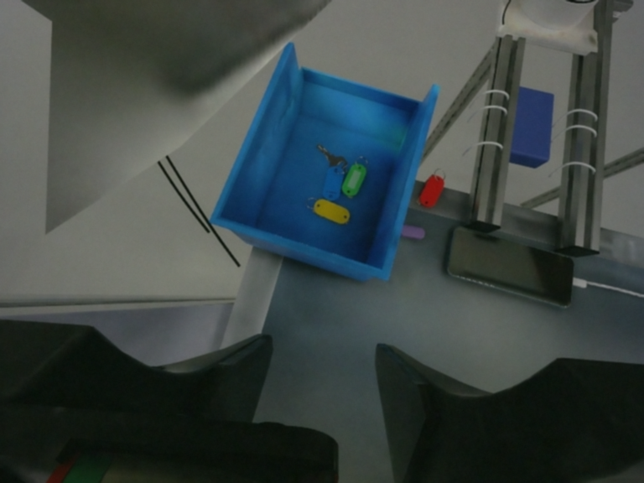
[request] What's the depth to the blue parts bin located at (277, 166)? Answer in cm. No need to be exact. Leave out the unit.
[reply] 36
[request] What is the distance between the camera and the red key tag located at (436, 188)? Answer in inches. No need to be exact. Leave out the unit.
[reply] 14
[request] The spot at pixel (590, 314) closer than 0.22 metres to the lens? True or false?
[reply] False
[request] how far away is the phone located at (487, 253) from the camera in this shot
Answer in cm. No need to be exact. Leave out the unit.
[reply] 34
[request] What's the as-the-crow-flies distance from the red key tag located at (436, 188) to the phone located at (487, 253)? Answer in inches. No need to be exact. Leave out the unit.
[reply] 4
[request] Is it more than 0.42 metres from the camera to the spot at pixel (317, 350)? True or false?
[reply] False
